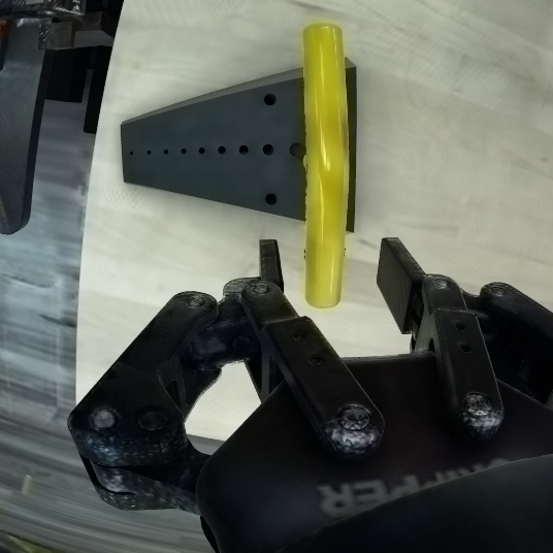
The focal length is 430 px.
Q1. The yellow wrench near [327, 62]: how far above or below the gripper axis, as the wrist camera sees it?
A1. 76 millimeters up

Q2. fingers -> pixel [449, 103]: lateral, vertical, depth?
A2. 150 millimeters right, 48 millimeters up, 209 millimeters forward

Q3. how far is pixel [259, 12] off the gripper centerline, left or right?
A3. 21 millimeters left

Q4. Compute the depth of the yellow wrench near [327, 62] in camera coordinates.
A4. 166 millimeters

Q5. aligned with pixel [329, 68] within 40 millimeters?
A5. no

